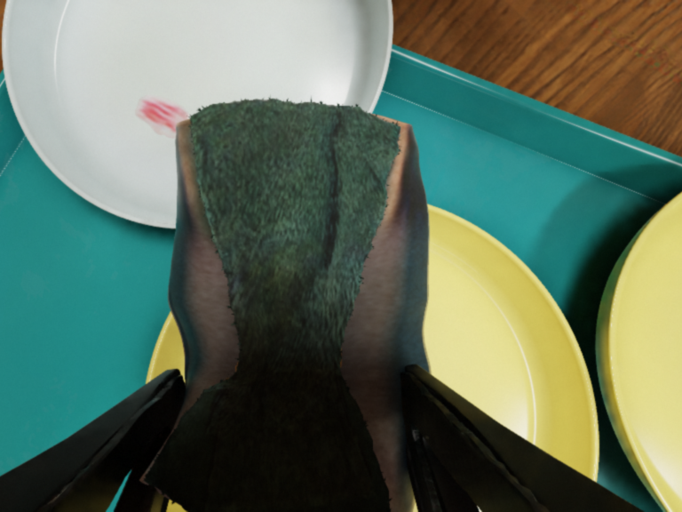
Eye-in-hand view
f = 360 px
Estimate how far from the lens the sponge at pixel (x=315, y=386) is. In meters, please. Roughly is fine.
0.08 m
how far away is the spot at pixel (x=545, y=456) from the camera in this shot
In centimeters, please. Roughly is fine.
6 cm
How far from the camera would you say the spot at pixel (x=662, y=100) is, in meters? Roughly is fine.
0.22 m
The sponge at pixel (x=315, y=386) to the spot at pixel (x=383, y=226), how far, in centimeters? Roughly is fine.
4 cm
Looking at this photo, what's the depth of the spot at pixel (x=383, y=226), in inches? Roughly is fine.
3 in
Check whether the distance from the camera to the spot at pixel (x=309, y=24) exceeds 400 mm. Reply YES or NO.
NO
